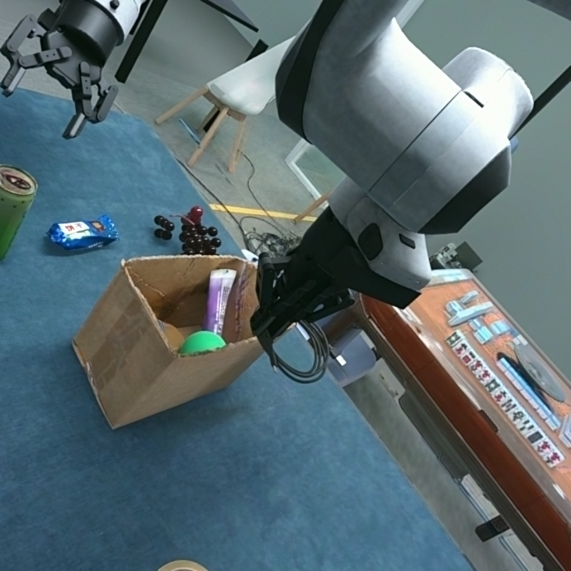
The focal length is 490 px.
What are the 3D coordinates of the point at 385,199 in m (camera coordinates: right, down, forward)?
(0.071, -0.061, 0.347)

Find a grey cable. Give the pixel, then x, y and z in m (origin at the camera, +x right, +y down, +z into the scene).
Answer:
(272, 356), at (-0.014, 0.078, 0.530)

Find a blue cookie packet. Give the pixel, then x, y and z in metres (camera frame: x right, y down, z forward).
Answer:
(80, 233), at (-0.307, -0.078, 0.729)

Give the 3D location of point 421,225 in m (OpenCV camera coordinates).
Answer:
(0.096, -0.042, 0.342)

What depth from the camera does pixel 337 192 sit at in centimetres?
45.7

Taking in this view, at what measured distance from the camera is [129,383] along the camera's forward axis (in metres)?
0.552

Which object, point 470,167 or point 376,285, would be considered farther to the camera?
point 376,285

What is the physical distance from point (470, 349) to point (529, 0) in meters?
1.349

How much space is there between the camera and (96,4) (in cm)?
64.3

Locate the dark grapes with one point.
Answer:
[188, 236]

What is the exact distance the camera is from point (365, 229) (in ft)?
1.389

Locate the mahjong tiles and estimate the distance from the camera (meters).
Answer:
(504, 364), 1.590 meters

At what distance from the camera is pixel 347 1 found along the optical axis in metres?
0.253

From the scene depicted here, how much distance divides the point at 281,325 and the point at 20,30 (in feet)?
1.593

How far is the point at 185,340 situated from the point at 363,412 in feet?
5.974

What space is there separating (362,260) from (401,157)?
11.9cm

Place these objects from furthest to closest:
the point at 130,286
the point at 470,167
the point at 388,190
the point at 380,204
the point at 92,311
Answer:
the point at 92,311, the point at 130,286, the point at 380,204, the point at 388,190, the point at 470,167

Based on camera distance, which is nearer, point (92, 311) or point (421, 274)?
point (421, 274)

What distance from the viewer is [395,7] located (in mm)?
253

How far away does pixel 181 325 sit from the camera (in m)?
0.764

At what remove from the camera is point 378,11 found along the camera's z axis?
249 millimetres
